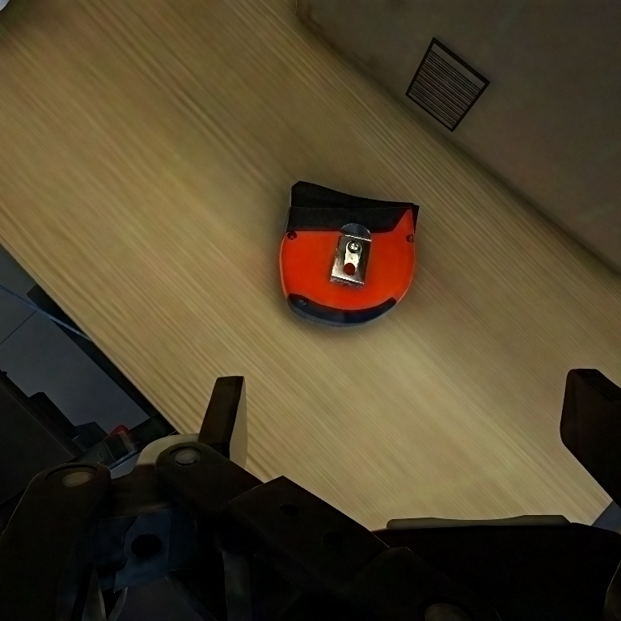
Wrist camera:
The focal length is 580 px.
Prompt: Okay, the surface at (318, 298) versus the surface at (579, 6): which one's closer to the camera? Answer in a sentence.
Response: Looking at the surface at (318, 298) and the surface at (579, 6), the camera sits closer to the surface at (579, 6).

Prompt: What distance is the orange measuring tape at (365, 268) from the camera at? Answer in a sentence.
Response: The camera depth at the orange measuring tape at (365, 268) is 12.9 in.

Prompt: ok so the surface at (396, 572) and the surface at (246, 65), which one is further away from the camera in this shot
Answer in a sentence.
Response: Given the surface at (396, 572) and the surface at (246, 65), the farther one from the lens is the surface at (246, 65).

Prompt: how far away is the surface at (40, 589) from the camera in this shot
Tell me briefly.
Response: The surface at (40, 589) is at a depth of 3.0 in.

